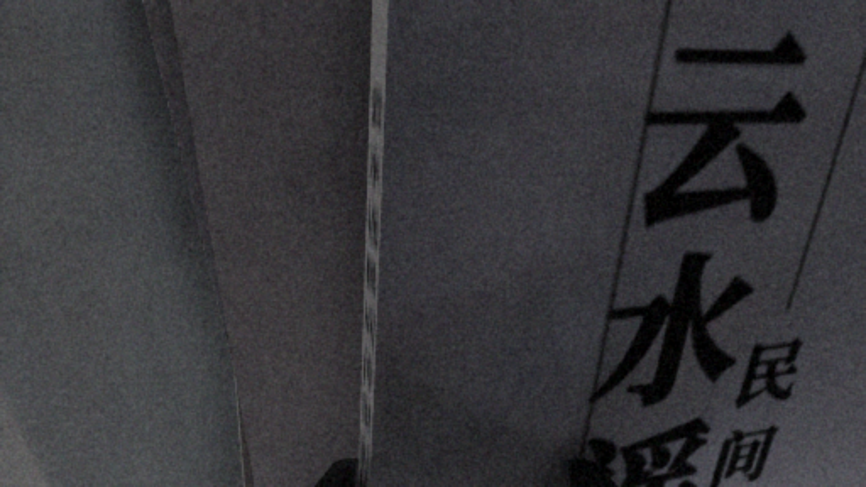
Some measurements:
Relative to the jaws and in their own frame, the spot at pixel <239, 103> is 3 cm left, 5 cm up and 3 cm forward.
Relative to the jaws and in their own frame, the spot at pixel <295, 374> is 3 cm left, 0 cm up and 2 cm forward.
Moving straight along its axis, the tool tip reaches the level of the spot at pixel <268, 437> after 2 cm.
Compared with the fingertips, the spot at pixel <268, 437> sits off to the side by 3 cm left.
